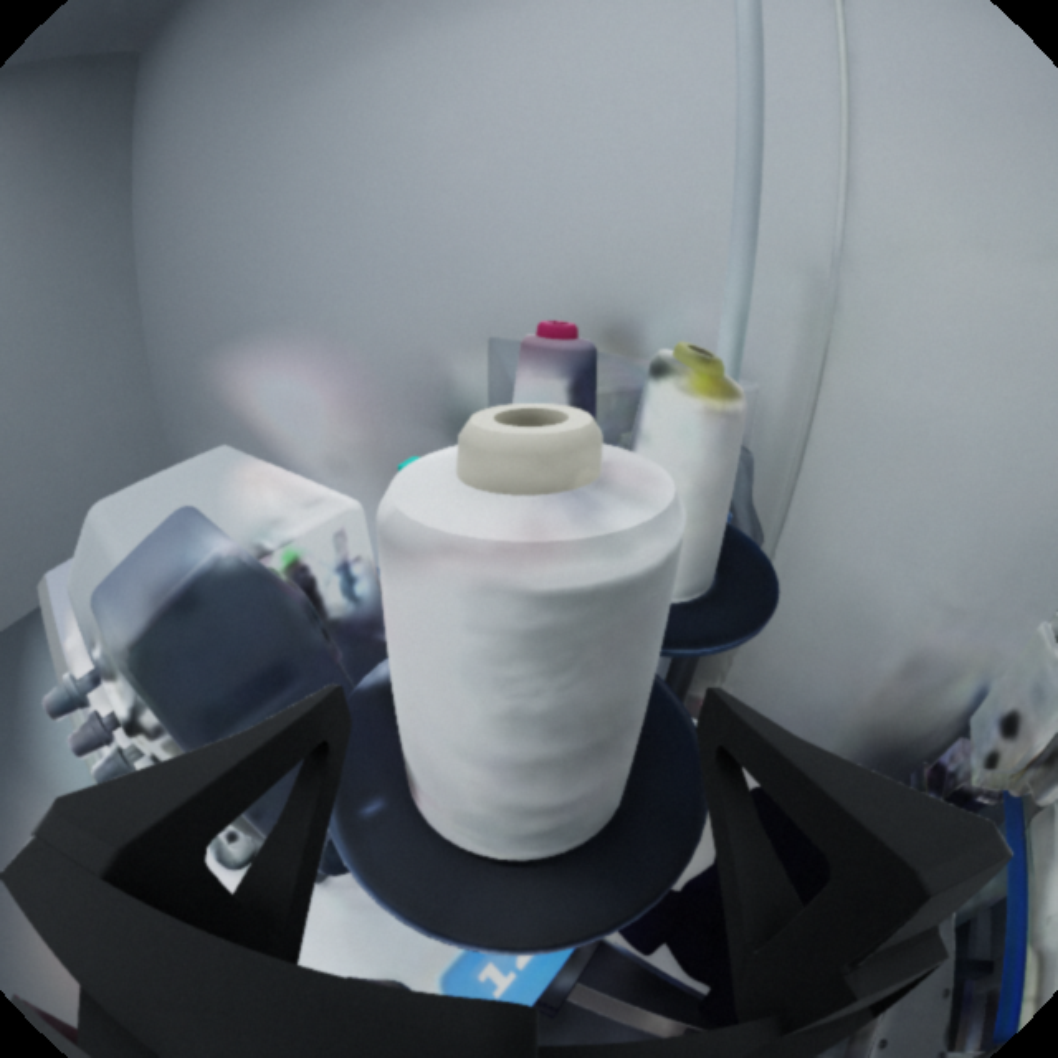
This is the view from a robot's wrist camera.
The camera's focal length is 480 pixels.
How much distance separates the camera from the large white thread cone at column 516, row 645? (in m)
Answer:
0.077 m.
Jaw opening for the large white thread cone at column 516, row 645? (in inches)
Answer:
2.2 in.
